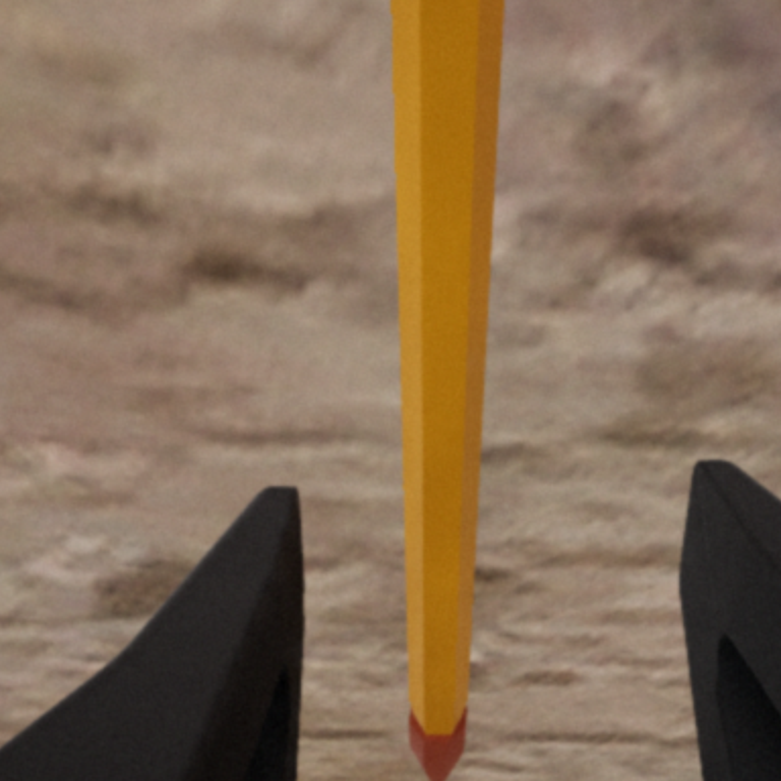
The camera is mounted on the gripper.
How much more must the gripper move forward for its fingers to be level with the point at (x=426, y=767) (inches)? 1.4 in
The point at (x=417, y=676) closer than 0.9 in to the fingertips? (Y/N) N
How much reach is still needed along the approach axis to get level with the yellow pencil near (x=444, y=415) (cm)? 0.9 cm
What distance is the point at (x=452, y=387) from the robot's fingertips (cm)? 1.3 cm
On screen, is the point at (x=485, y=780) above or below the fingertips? below
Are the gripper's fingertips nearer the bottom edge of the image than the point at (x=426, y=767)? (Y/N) N
